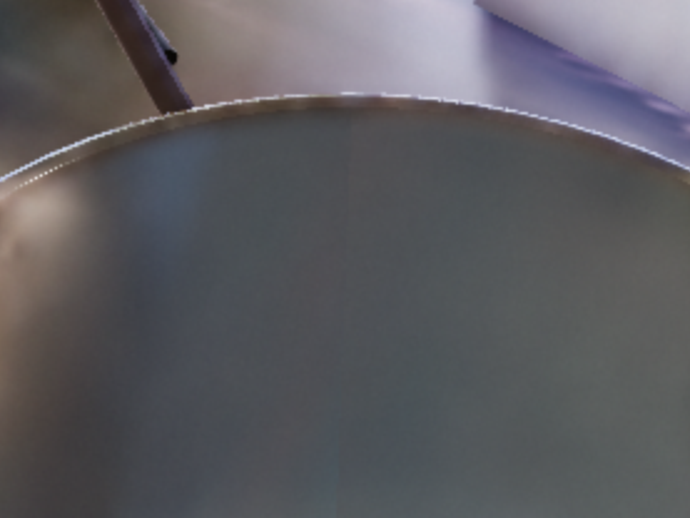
### what is distance of pixel (x=170, y=280) to the camera
Use centimeters.
9.6

### Which has the larger depth value, pixel (x=105, y=58) or pixel (x=51, y=178)?
pixel (x=105, y=58)

### Let me check the distance from pixel (x=51, y=178) to pixel (x=105, y=58). Use centimeters.
15.7

